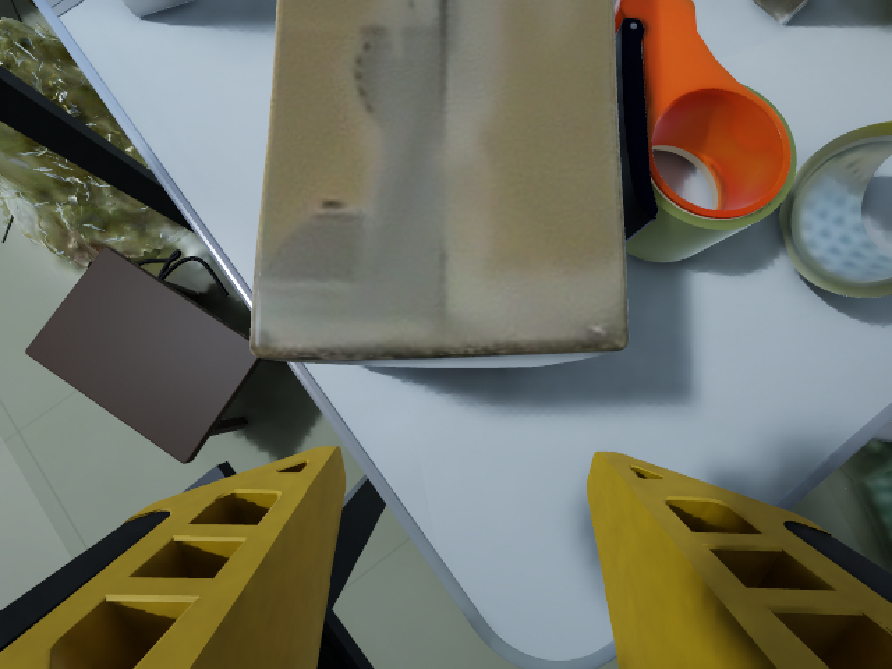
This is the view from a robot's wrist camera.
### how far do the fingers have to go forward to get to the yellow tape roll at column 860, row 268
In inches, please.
6.6 inches.

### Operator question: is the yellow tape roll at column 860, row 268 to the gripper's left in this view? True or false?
False.

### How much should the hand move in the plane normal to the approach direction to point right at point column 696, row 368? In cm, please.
Right by 15.7 centimetres, down by 7.3 centimetres.

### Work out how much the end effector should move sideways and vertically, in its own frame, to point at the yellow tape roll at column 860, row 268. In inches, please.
Right by 9.9 inches, down by 0.4 inches.

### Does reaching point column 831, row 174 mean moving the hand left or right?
Right.

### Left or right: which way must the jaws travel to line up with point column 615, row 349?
Right.

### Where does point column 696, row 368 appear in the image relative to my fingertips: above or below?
Above.

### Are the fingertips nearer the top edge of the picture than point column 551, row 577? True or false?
True.

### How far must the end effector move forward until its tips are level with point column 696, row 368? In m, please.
0.147 metres.

